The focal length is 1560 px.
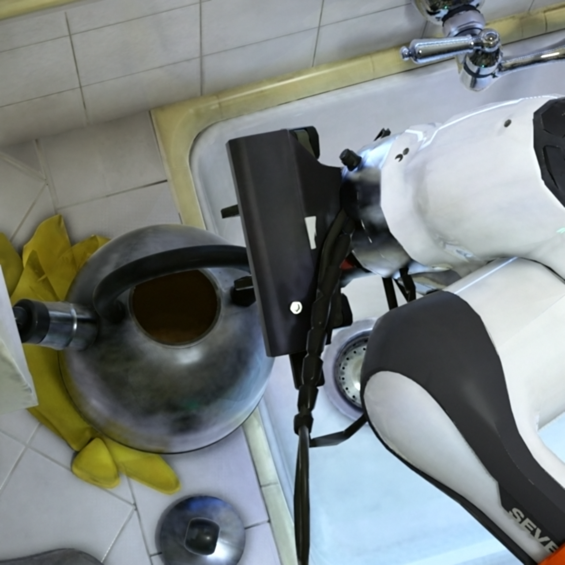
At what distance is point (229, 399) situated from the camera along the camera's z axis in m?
1.283

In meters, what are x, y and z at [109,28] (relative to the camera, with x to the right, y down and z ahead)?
(-0.140, -0.206, 1.261)

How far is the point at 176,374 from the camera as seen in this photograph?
4.117ft

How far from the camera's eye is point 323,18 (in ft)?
4.491

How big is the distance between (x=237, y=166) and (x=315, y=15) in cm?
46.9

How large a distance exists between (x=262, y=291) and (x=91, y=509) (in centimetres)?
49.9

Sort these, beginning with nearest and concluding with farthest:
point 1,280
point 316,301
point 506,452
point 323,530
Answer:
point 506,452, point 316,301, point 1,280, point 323,530

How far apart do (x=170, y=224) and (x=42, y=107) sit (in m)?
0.167

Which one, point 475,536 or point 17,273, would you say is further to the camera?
point 475,536

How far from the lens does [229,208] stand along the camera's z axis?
3.617 ft

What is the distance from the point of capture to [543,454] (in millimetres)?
810

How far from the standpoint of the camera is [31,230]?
4.660ft

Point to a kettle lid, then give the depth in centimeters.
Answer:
(190, 521), 131.4 centimeters

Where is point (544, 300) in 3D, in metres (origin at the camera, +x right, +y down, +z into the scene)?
(0.142, 0.010, 0.844)

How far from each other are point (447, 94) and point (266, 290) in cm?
68.0

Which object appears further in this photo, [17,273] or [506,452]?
[17,273]

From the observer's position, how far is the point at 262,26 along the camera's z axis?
134.8 centimetres

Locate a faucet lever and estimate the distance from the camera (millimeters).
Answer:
(427,46), 1276 millimeters

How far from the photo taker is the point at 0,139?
1419 millimetres
